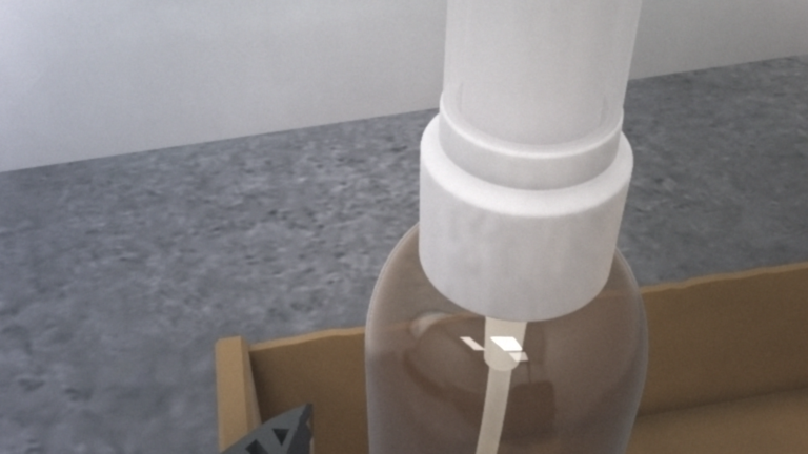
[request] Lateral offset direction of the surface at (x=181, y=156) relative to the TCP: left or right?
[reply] Left.
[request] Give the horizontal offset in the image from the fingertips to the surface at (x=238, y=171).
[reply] 0.060 m to the left.
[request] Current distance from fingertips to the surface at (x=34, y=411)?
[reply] 0.127 m.
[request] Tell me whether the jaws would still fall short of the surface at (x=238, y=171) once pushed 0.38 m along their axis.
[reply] No.
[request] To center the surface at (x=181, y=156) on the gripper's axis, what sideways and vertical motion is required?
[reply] 0.080 m to the left, then 0.019 m down.
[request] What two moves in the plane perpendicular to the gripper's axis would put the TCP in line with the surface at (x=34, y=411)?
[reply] 0.093 m to the left, then 0.050 m down.
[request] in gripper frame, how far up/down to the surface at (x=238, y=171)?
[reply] 0.022 m down.
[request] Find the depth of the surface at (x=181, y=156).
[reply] 0.281 m.
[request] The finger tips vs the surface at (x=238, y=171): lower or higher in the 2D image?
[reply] Lower.
